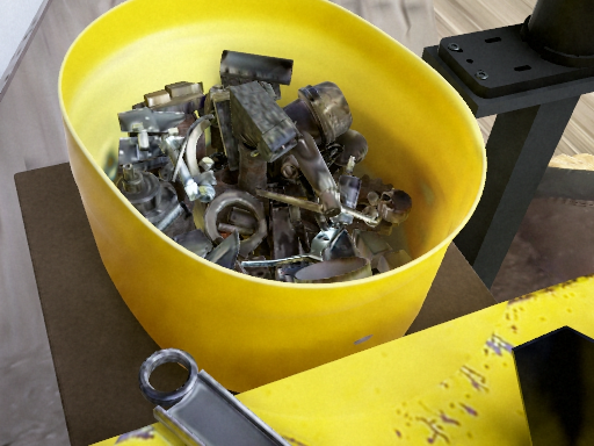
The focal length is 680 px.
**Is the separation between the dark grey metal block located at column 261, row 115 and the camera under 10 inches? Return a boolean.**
False

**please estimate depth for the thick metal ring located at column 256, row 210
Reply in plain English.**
The range from the camera to the thick metal ring located at column 256, row 210 is 18.9 inches.

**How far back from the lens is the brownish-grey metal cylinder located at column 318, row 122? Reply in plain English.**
Seen from the camera, the brownish-grey metal cylinder located at column 318, row 122 lies at a depth of 18.9 inches.

